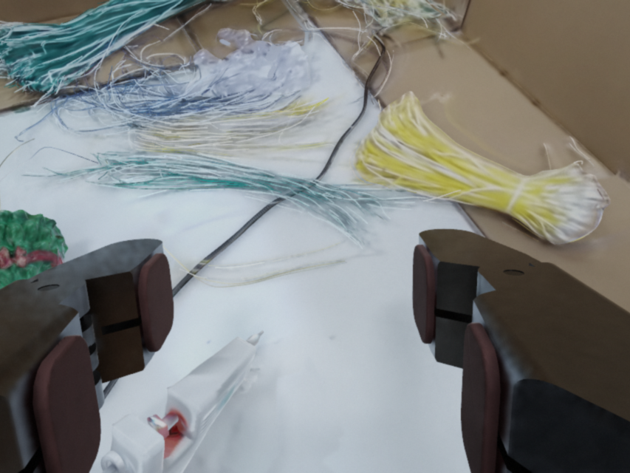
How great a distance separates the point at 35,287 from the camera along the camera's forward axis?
0.114 metres

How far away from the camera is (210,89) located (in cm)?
51.4

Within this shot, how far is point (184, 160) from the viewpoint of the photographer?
46.1cm

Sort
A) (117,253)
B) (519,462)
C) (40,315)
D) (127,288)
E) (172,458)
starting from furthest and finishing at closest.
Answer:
(172,458) > (117,253) > (127,288) > (40,315) > (519,462)

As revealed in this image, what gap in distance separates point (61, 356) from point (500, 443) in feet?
0.275

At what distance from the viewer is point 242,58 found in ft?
1.805

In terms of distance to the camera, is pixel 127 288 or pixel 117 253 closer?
pixel 127 288

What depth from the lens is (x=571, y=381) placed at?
0.208 ft

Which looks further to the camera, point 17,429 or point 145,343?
point 145,343

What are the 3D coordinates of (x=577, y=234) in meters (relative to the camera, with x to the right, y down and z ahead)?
(0.227, -0.002, 0.377)

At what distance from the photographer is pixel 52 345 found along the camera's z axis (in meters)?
0.085

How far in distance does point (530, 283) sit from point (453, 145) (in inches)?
13.78

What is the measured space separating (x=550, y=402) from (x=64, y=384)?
86 mm

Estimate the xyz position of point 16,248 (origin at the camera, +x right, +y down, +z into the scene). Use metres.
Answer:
(-0.205, 0.008, 0.297)

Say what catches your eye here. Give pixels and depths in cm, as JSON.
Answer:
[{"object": "black power cord", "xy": [208, 258], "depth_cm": 38.5}, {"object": "white hot glue gun", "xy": [131, 449], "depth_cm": 20.4}]

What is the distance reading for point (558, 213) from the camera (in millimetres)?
379

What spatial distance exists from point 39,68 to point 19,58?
2.3 centimetres

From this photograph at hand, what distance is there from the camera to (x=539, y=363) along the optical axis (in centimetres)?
6.9
